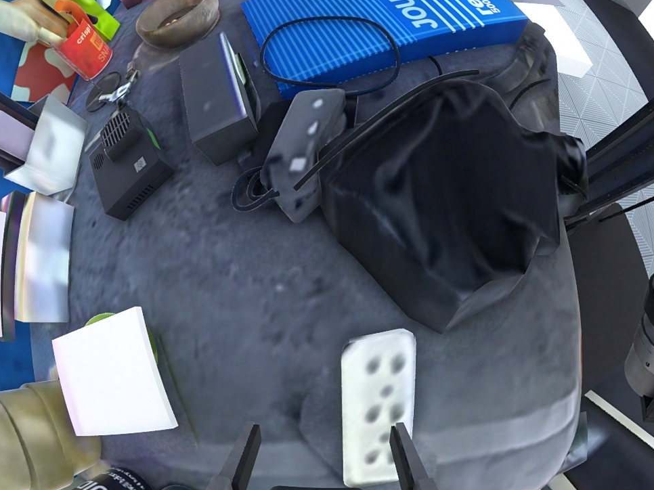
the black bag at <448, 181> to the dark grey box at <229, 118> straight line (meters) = 0.158
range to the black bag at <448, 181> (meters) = 0.164
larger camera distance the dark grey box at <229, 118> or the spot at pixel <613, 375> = spot at pixel <613, 375>
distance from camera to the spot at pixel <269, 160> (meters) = 0.199
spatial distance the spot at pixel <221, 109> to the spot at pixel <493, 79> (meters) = 0.252
